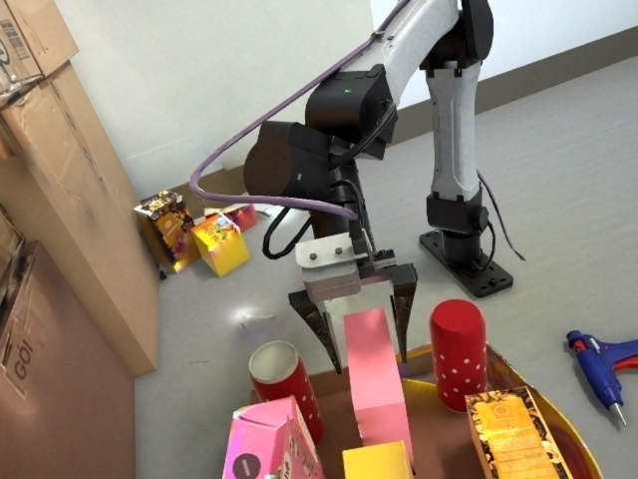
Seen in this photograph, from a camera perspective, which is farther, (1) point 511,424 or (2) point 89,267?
(2) point 89,267

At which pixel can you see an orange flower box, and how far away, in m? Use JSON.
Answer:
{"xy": [507, 444], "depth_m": 0.400}

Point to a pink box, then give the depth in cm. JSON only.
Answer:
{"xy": [374, 391], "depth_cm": 39.5}

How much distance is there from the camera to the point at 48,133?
617mm

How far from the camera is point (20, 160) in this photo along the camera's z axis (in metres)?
0.520

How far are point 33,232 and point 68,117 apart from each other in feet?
0.819

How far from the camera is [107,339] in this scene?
0.680m

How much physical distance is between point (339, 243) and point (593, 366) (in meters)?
0.406

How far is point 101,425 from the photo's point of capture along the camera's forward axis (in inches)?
21.24

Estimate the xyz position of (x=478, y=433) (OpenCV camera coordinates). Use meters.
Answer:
(0.148, 0.179, 0.414)

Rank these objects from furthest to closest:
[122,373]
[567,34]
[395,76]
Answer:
[567,34] → [122,373] → [395,76]

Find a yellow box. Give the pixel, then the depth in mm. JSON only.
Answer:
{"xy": [226, 247], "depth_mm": 912}

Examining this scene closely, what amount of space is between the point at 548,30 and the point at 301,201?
4.446ft

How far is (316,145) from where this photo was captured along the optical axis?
39.6cm

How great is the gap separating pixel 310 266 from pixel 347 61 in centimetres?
23.8

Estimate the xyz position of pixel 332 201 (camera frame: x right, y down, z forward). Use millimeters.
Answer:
(13, -36, 425)

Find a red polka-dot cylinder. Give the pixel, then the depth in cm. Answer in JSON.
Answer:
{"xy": [449, 331], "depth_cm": 45.5}

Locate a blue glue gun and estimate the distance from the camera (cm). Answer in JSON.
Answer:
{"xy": [602, 362], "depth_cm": 55.4}

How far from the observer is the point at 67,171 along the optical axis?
640 mm

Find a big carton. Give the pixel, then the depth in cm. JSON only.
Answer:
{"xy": [41, 167], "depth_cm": 55.7}

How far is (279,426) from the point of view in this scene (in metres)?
0.363

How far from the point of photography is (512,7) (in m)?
1.245

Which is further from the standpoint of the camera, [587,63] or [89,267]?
[587,63]
